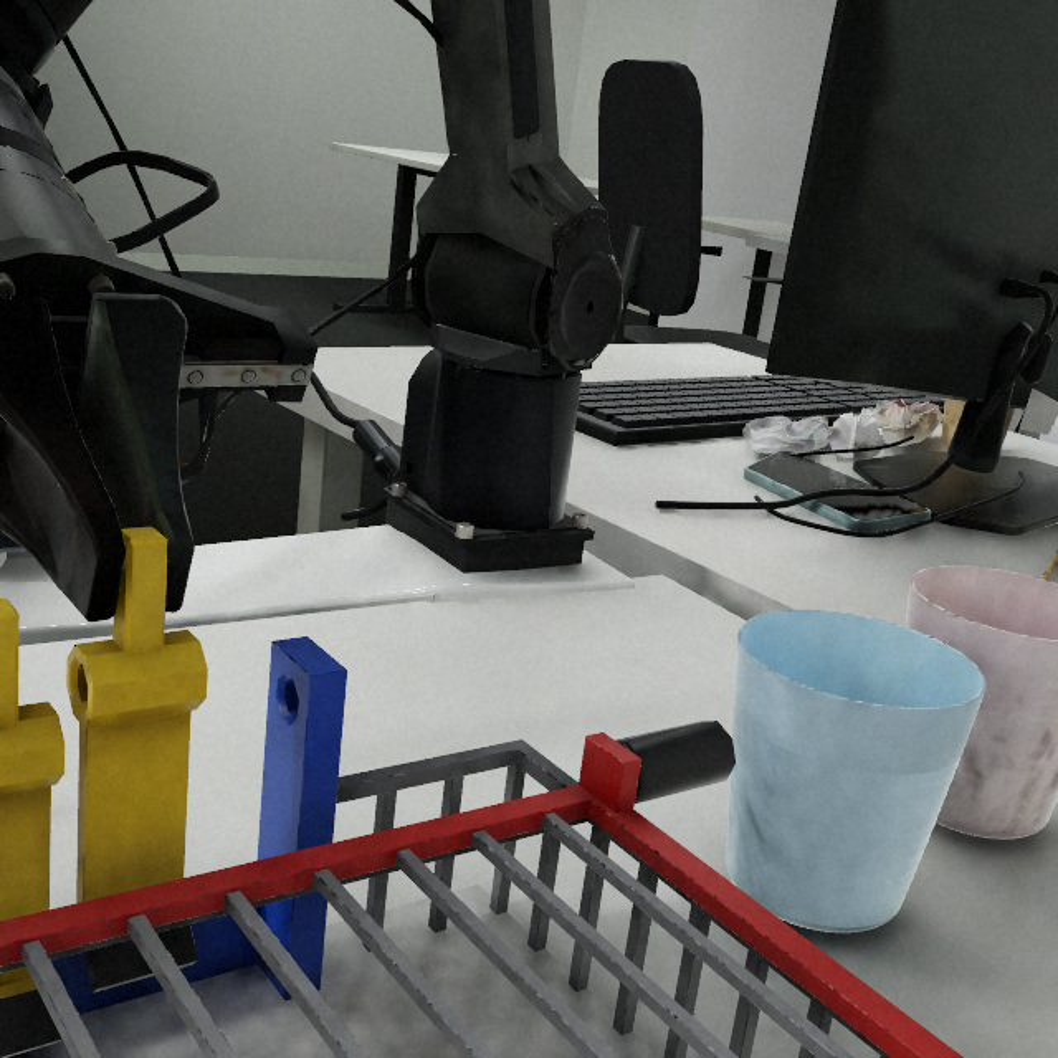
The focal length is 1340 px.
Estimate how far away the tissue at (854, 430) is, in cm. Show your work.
Physical span ≈ 3.9 cm
Edges: (830, 432), (880, 428)
Span in the image = √((880 − 830)² + (432 − 428)²) = 50 px
Depth = focal length × physical span / span in the image = 1340 × 3.9 / 50 = 104.5 cm
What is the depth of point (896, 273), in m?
0.845
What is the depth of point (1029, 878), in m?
0.464
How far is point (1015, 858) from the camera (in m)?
0.476
